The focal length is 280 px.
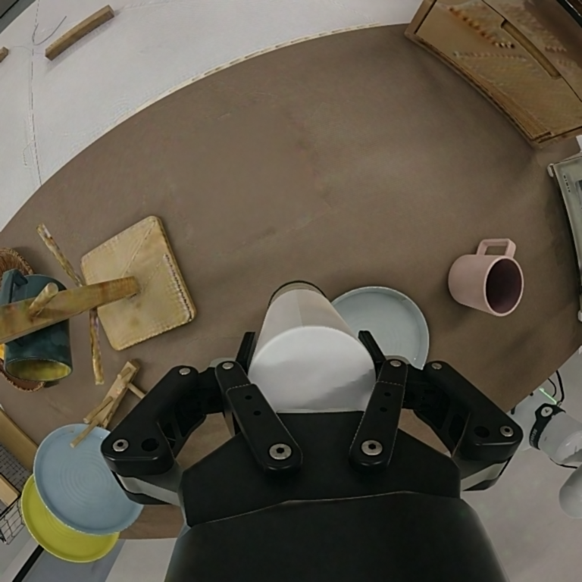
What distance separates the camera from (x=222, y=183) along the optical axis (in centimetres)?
37.0

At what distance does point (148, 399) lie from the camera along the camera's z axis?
91 mm

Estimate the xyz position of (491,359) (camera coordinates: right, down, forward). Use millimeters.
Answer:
(362, 124, 414)

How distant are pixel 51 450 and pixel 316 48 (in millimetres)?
764

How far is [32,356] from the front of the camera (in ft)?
0.575

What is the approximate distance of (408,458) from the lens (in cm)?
6.9

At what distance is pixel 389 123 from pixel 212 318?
39.4 cm

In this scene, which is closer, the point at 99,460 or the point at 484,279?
the point at 484,279

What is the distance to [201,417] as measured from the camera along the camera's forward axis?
11.5 cm

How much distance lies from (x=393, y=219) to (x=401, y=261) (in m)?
0.061

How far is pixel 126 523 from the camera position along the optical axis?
27.0 cm

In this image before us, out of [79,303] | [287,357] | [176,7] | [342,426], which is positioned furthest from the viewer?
[176,7]

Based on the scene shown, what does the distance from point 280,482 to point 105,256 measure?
424 mm

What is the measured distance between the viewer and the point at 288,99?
354mm

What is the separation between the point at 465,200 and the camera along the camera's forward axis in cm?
37.7

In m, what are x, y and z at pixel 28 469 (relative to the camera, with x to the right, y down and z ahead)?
(-0.734, 0.499, 0.432)

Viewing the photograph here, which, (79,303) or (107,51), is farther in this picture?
(107,51)

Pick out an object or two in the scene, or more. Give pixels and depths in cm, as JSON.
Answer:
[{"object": "pink cup", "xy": [480, 278], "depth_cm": 30.7}, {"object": "wooden cup rack", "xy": [135, 311], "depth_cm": 37.8}, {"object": "wooden plate rack", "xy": [124, 380], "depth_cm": 37.5}]
